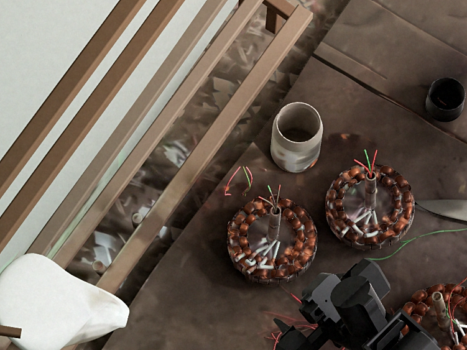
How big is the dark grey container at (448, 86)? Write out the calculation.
True size ≈ 7.2 cm
Edge pixels: (439, 121), (451, 77)
Apparent size = sqrt((451 - 439)^2 + (121 - 77)^2) = 46 px
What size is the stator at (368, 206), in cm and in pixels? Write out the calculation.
True size ≈ 14.3 cm
Edge pixels: (338, 238), (401, 174)
Apparent size = sqrt((401 - 338)^2 + (238 - 174)^2) = 90 px
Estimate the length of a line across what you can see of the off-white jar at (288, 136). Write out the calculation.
True size ≈ 7.6 cm
Edge pixels: (271, 134), (321, 140)
Apparent size = sqrt((321 - 271)^2 + (140 - 134)^2) = 50 px
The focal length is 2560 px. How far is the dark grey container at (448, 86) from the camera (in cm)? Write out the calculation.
Depth = focal length * true size / apparent size = 2560 * 7.2 / 46 = 400.7 cm
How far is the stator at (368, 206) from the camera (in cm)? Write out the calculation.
Depth = focal length * true size / apparent size = 2560 * 14.3 / 90 = 406.8 cm
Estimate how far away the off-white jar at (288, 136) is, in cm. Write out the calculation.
Depth = focal length * true size / apparent size = 2560 * 7.6 / 50 = 389.1 cm
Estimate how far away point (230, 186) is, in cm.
396.5
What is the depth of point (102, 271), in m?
3.861
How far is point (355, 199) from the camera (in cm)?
391.9
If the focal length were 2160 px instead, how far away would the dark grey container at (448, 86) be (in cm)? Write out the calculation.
Depth = focal length * true size / apparent size = 2160 * 7.2 / 46 = 338.1 cm
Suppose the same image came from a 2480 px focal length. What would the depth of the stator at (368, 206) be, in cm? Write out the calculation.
Depth = focal length * true size / apparent size = 2480 * 14.3 / 90 = 394.0 cm
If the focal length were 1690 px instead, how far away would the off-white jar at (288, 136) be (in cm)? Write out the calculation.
Depth = focal length * true size / apparent size = 1690 * 7.6 / 50 = 256.9 cm
